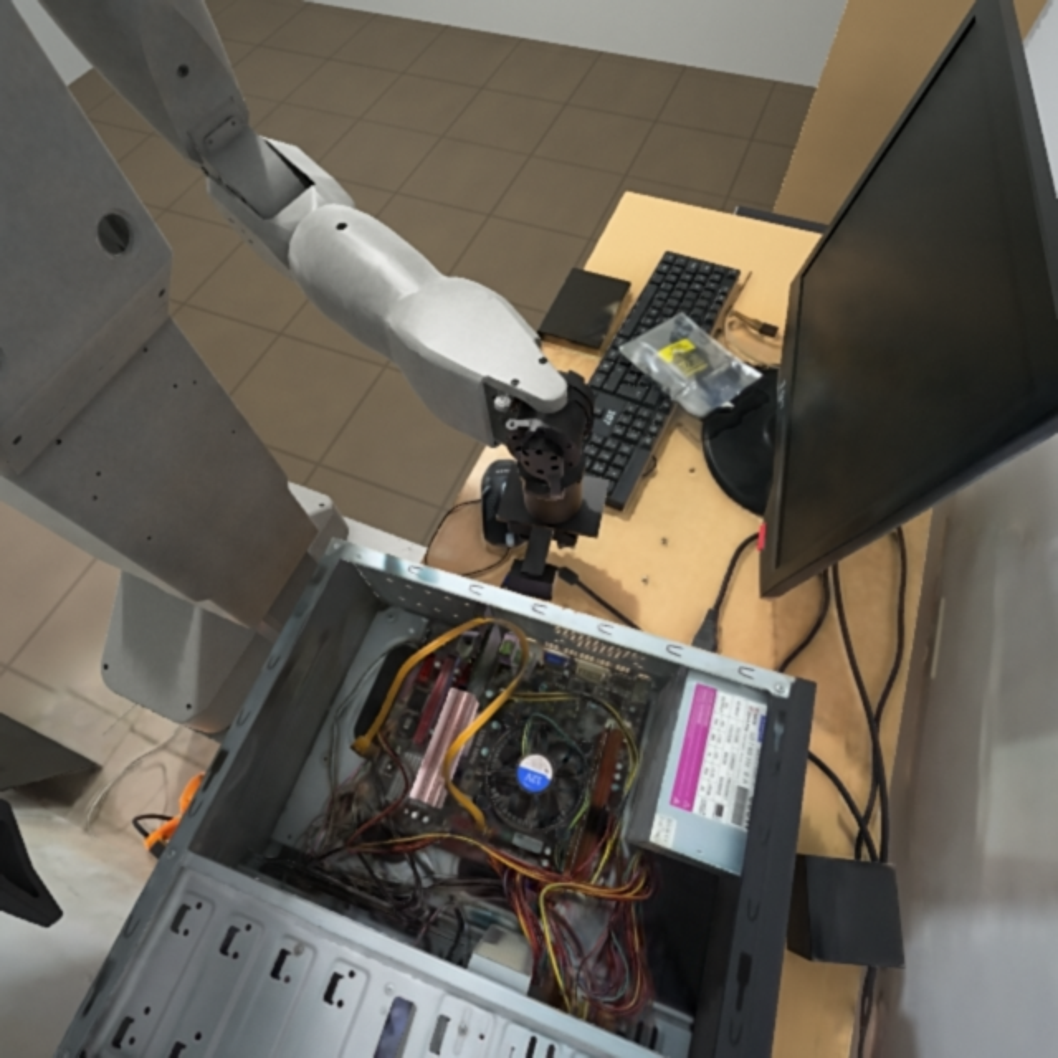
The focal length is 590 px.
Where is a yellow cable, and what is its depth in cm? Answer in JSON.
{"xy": [437, 642], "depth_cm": 51.4}
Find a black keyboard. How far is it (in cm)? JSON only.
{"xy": [625, 448], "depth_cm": 72.1}
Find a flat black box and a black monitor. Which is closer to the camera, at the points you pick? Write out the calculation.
Flat black box: pixel (597, 296), depth ≈ 85.6 cm
Black monitor: pixel (827, 453), depth ≈ 53.8 cm
Depths: 53.8 < 85.6
Closer: black monitor
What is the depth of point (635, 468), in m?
0.714
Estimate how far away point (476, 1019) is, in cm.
36.8
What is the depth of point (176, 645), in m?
0.990
